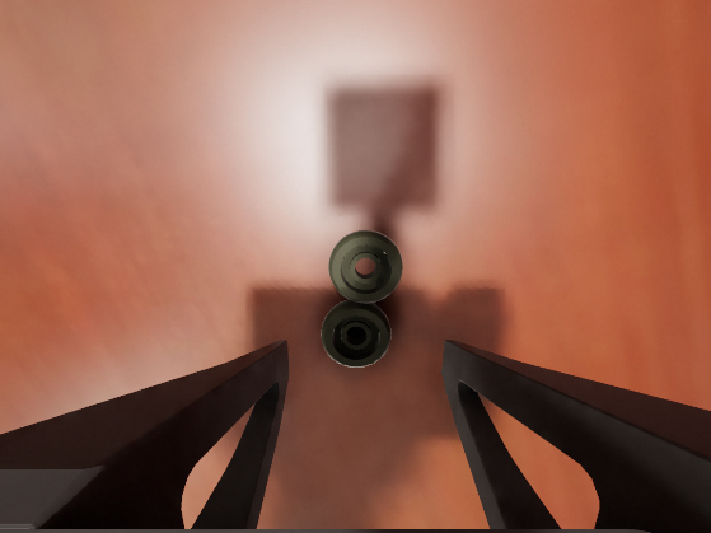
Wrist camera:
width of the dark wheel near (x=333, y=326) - 2.7 cm
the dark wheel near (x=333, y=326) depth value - 11.6 cm
